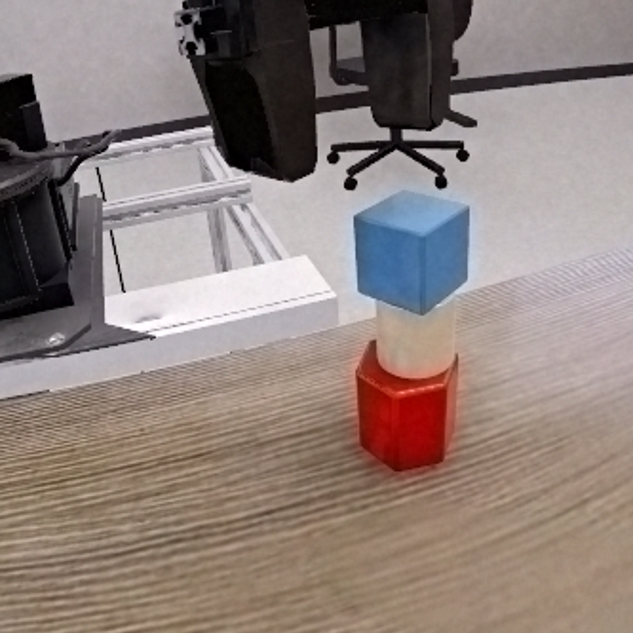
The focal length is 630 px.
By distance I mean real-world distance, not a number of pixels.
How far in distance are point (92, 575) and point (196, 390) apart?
0.110 meters

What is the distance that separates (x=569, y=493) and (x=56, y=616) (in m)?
0.187

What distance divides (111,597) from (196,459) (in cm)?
7.3

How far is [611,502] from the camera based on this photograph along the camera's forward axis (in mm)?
210

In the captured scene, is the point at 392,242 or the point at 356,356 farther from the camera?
the point at 356,356

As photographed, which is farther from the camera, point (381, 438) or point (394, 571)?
point (381, 438)

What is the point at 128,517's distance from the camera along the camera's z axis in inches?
8.93

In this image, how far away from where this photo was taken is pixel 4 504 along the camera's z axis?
23.1 cm

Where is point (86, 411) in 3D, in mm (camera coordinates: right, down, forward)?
(-108, 47, 283)

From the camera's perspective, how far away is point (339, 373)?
0.297m

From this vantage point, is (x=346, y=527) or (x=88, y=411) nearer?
(x=346, y=527)

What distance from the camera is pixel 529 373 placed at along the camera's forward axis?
0.282 meters

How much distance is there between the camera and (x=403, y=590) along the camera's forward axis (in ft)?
0.633

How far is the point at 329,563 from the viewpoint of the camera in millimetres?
205

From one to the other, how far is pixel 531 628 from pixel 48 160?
1.076 feet

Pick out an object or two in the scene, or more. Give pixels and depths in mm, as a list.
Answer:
- red hexagonal block [403, 434]: 228 mm
- blue cube [403, 238]: 193 mm
- wooden cylinder [422, 352]: 217 mm

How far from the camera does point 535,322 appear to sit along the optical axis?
317 mm

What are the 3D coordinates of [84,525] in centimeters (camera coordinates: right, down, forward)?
(-8.8, 8.3, 22.3)
